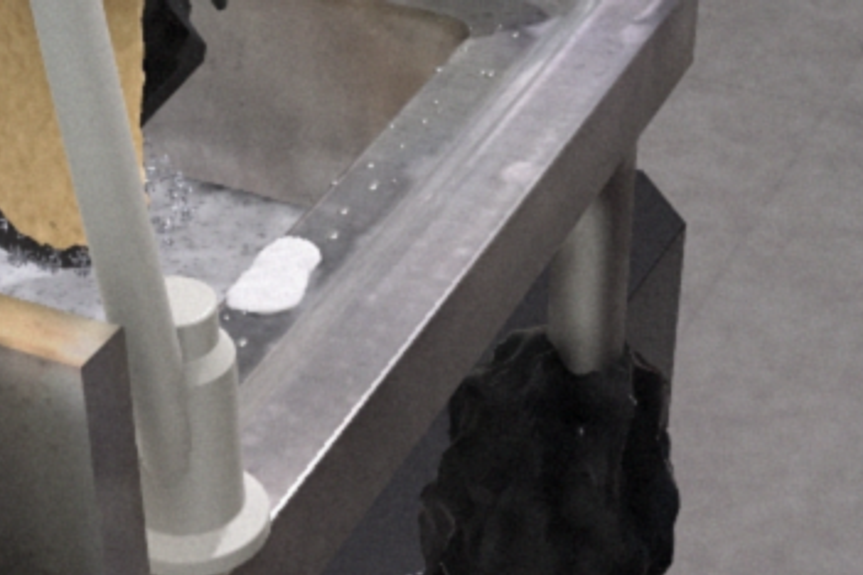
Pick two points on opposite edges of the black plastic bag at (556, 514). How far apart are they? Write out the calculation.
True size ≈ 12.8 cm
Edges: (424, 486), (673, 540)
Size in pixels = √((673 − 424)² + (540 − 486)²) = 255 px
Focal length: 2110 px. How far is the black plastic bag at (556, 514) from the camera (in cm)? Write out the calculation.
Distance from the camera = focal length × true size ÷ size in pixels = 2110 × 12.8 ÷ 255 = 105.9 cm
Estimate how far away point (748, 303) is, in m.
2.060
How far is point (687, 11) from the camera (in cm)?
92.4
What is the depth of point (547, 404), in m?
1.021
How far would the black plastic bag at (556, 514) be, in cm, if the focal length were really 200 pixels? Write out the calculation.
Distance from the camera = focal length × true size ÷ size in pixels = 200 × 12.8 ÷ 255 = 10.0 cm
